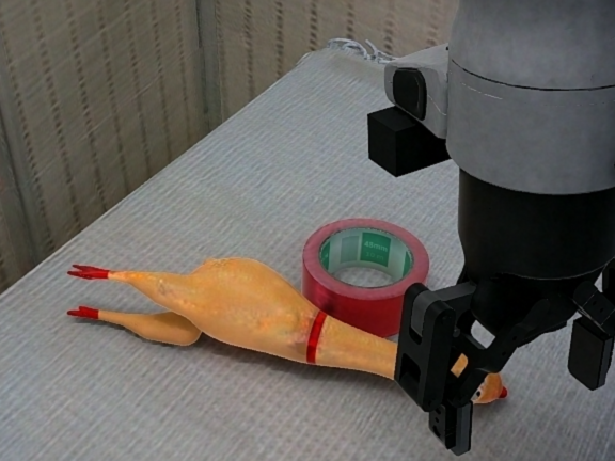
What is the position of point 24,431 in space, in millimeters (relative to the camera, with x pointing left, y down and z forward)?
(201, 143, 597)

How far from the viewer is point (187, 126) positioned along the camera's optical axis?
4.465 feet

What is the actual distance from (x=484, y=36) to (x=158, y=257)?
47.2 cm

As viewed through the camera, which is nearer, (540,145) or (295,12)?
(540,145)

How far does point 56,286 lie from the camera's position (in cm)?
71.5

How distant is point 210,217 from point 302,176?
111 mm

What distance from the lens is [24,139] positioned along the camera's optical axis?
3.094ft

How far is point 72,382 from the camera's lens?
0.633 metres

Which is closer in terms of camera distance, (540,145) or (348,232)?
(540,145)

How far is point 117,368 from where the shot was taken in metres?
0.646

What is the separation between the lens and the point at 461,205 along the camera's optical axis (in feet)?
1.295

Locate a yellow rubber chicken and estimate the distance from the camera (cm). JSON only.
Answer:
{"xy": [245, 305], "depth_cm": 61.8}

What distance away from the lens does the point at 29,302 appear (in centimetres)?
69.9

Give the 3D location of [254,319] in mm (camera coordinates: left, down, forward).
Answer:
(39, 65, 619)

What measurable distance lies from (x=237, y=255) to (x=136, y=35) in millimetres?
513

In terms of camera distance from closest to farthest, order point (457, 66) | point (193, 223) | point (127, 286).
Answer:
point (457, 66) → point (127, 286) → point (193, 223)

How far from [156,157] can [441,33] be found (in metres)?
0.454

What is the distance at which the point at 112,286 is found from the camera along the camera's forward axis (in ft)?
2.352
